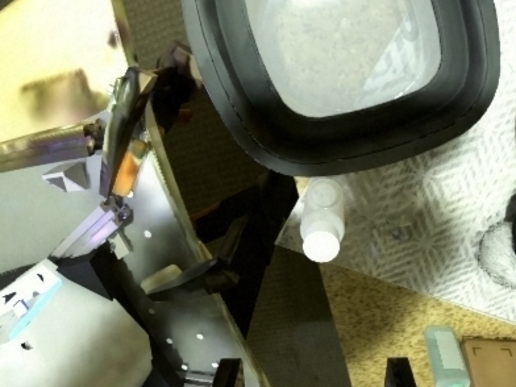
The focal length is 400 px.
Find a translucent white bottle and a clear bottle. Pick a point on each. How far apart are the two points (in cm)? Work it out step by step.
Translucent white bottle: at (324, 191), depth: about 32.4 cm
Clear bottle: at (445, 370), depth: about 37.8 cm
Offset in the image plane: about 21.3 cm
Depth offset = 37.8 - 32.4 = 5.4 cm
Total distance = sqrt(offset in the image plane^2 + depth offset^2) = sqrt(21.3^2 + 5.4^2) = 22.0 cm
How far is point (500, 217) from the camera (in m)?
0.363
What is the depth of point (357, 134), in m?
0.242
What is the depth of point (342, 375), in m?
1.749
